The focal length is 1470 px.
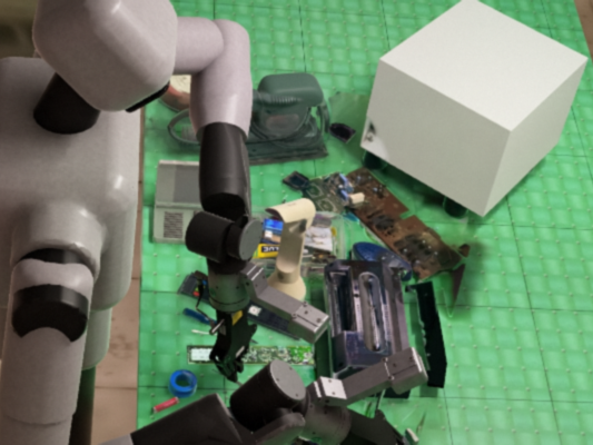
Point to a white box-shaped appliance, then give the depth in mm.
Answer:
(466,137), 2365 mm

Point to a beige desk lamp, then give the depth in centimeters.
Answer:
(297,218), 216.7 centimeters

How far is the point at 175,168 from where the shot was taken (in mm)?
2395

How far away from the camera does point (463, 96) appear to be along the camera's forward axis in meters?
2.35

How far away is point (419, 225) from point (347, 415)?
72.0 centimetres

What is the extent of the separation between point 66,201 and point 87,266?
0.256ft

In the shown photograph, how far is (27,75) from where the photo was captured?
70.09 inches

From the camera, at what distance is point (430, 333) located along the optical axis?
2.28m

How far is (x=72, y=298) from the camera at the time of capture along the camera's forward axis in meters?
1.59

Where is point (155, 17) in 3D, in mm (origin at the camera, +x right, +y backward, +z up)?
(-158, -1649, 230)

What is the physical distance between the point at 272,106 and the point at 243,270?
1.715ft

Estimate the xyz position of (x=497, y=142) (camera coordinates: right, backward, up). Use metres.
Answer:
(0.319, -2.332, 0.126)

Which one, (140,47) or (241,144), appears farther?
(241,144)

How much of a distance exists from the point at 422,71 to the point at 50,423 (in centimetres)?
98.9

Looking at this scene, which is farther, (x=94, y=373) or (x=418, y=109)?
(x=418, y=109)

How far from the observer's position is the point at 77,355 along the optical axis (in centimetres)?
164.0

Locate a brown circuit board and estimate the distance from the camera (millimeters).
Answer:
(375,203), 2497 millimeters

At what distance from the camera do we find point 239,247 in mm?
1976

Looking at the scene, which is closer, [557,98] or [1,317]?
[1,317]

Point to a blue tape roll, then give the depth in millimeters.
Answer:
(178, 377), 2177 millimeters

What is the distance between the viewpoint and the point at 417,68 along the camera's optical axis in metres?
2.38
